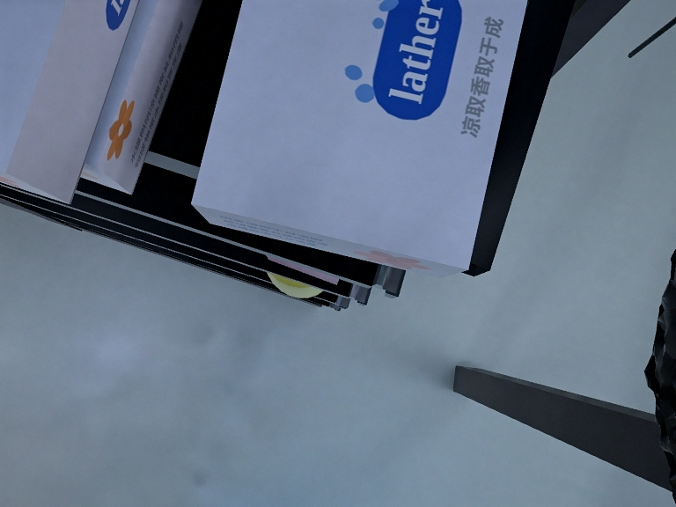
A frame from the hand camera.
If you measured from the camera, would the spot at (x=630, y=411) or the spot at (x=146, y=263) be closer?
the spot at (x=630, y=411)
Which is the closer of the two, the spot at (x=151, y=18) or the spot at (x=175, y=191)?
the spot at (x=151, y=18)
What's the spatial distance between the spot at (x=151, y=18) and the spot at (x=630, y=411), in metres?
0.597 m
